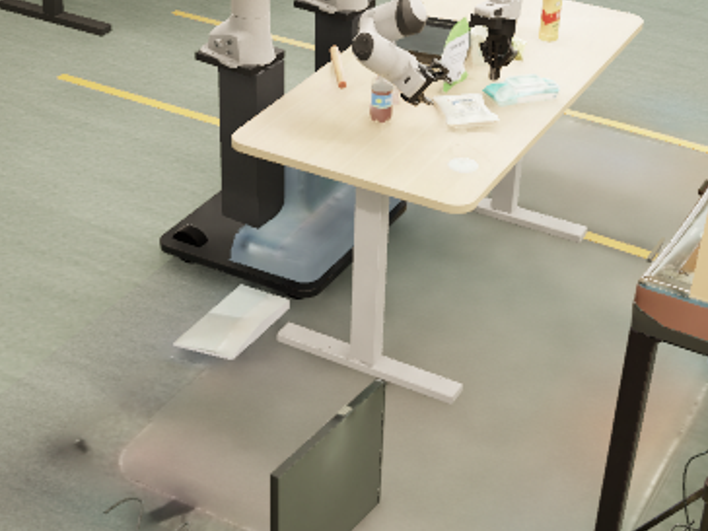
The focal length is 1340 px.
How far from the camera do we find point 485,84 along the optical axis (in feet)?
12.519

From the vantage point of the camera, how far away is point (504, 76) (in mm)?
3863

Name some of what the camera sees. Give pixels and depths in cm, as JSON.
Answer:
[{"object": "white bag", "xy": [465, 113], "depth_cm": 358.4}, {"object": "dark upright panel", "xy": [325, 493], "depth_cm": 314.9}, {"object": "teal wet wipes pack", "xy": [530, 84], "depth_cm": 370.3}, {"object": "cola bottle", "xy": [380, 84], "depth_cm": 352.6}]

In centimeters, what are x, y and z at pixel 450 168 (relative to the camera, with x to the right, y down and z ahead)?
(24.4, -24.7, 339.9)

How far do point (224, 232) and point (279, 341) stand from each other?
1.733ft

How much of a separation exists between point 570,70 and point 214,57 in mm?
1036

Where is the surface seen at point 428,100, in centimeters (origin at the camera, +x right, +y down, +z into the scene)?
(20.0, -44.1, 357.3)

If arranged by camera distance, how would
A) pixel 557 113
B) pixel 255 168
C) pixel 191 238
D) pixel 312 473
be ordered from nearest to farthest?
pixel 312 473 → pixel 557 113 → pixel 255 168 → pixel 191 238

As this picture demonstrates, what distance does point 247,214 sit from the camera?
4.106m

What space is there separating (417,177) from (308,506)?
857 mm

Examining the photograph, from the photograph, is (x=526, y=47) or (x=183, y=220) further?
(x=183, y=220)

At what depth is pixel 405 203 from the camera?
454.6 centimetres

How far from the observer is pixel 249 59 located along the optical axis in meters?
3.830

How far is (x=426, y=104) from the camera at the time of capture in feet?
11.742

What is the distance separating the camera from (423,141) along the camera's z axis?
11.546 feet

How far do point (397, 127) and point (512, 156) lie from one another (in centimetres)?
32.7

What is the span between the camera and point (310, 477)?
3.053m

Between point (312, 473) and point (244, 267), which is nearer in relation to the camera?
point (312, 473)
